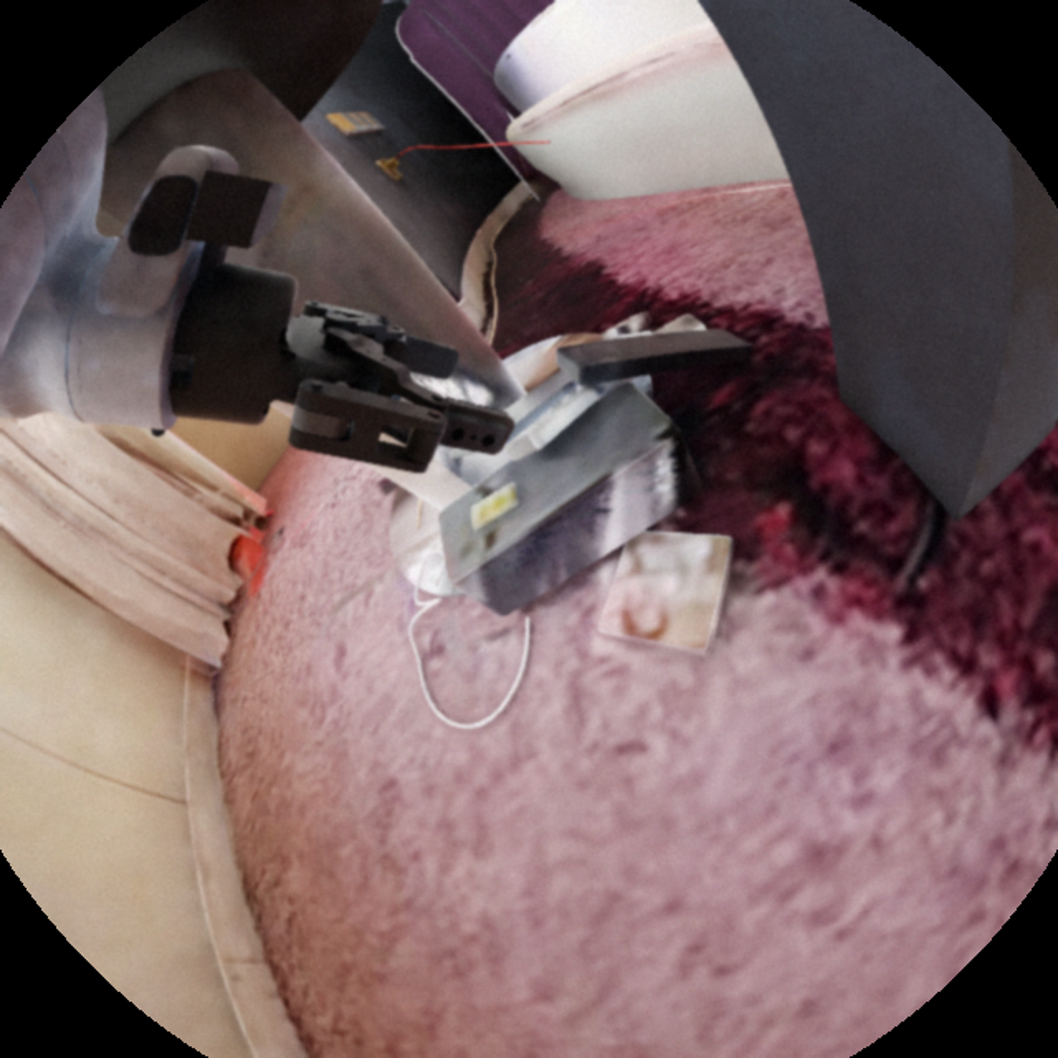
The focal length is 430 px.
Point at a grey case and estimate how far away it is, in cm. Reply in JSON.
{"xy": [511, 566], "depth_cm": 30.7}
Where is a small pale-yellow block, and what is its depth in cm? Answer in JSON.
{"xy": [491, 506], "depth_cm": 31.8}
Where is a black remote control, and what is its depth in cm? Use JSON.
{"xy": [680, 357], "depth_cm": 31.8}
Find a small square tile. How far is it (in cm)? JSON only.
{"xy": [690, 569], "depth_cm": 28.1}
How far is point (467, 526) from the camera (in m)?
0.329
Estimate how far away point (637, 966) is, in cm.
15.7
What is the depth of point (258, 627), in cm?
74.2
